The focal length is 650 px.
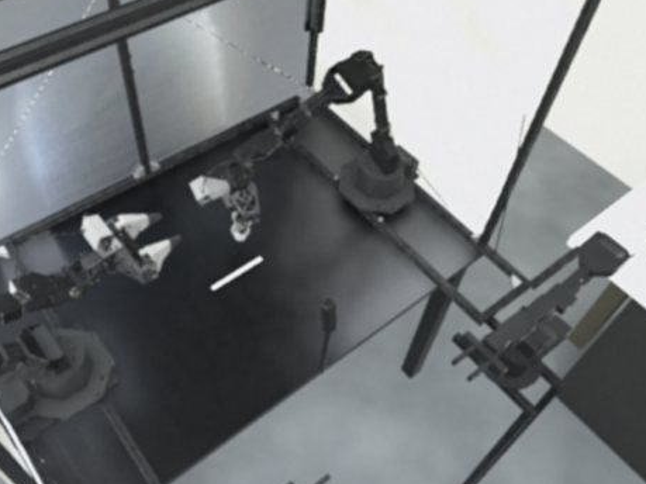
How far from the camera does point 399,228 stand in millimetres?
1754

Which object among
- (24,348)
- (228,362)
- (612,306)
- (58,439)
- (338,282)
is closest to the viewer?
(24,348)

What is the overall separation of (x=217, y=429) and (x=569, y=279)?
79.2 centimetres

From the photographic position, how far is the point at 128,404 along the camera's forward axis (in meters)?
1.400

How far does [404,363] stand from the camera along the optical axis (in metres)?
2.278

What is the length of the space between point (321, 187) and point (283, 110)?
1.064 feet

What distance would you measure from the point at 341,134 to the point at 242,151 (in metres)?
0.554

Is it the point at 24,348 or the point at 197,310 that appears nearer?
the point at 24,348

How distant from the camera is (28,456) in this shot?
1295mm

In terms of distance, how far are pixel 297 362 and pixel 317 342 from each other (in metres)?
0.069

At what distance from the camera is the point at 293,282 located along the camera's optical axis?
63.95 inches

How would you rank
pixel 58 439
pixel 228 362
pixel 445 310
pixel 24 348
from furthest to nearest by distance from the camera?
pixel 445 310
pixel 228 362
pixel 58 439
pixel 24 348

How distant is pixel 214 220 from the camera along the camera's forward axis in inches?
67.72

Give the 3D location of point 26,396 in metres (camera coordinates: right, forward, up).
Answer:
(-0.607, 1.305, -0.315)

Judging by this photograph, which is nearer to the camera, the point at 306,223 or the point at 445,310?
the point at 306,223

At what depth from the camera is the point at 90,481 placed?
4.258 ft

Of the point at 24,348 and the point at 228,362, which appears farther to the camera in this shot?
the point at 228,362

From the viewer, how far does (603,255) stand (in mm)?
1357

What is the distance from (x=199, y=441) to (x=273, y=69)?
3.387 ft

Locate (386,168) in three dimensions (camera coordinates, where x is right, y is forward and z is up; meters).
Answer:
(0.162, 1.687, 0.190)

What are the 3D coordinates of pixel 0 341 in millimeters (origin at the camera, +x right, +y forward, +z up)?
(-741, 1461, -228)

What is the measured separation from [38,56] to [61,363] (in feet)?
3.017

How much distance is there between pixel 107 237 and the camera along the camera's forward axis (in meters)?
1.156
